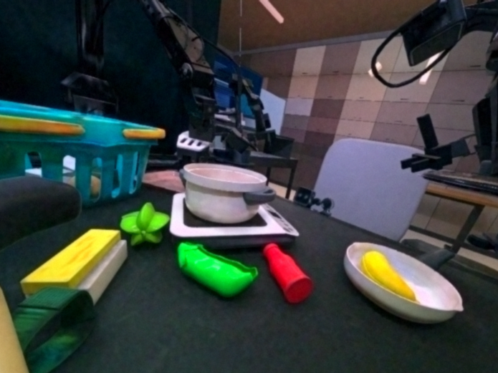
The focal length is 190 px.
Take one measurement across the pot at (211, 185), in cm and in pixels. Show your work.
Real size ≈ 11.6 cm
Edges: (185, 189), (274, 199)
Apparent size = sqrt((274 - 185)^2 + (199 - 189)^2) = 90 px
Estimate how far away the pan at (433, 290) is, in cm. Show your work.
Real size ≈ 11.6 cm
Edges: (350, 280), (453, 286)
Apparent size = sqrt((453 - 350)^2 + (286 - 280)^2) = 103 px
Depth = focal length * real size / apparent size = 190 * 11.6 / 103 = 21.4 cm
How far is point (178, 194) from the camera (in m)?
0.328
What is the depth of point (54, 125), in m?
0.205
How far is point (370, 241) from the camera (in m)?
0.373
